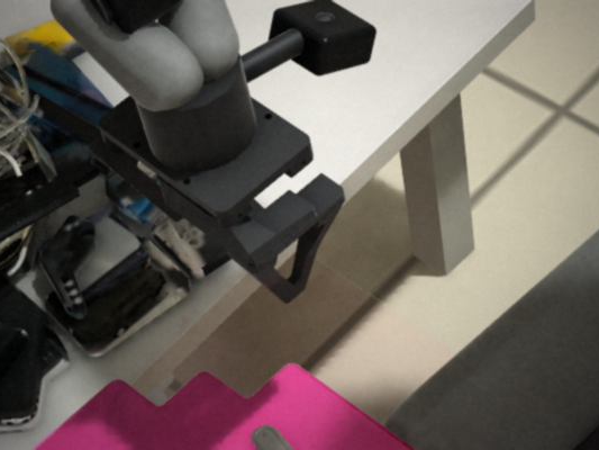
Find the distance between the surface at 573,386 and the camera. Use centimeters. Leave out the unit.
138

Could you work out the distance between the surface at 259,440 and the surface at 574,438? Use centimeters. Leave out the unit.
38

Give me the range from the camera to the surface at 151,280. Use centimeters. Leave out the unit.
134

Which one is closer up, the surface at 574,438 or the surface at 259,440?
surface at 259,440

